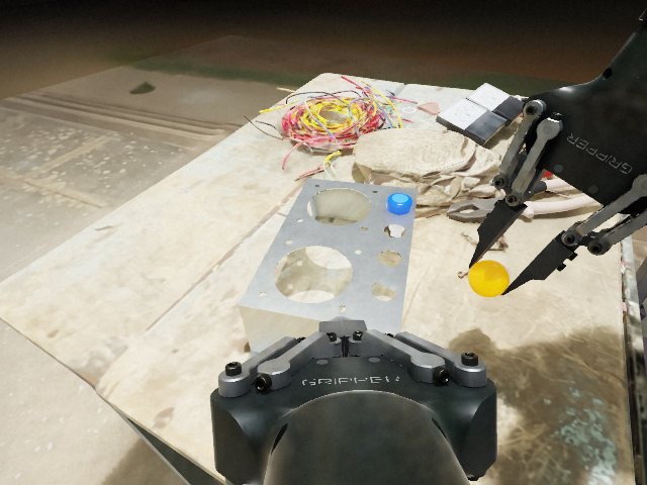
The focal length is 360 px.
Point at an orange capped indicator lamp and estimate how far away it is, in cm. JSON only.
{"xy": [496, 282], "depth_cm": 25.2}
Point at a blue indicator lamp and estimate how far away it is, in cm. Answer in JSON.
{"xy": [398, 207], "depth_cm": 37.7}
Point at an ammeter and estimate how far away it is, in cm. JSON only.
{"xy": [514, 106], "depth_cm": 63.4}
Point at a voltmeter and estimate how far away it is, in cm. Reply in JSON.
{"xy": [457, 118], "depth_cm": 58.8}
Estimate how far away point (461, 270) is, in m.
0.402
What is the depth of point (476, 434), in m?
0.105
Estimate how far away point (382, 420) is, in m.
0.078
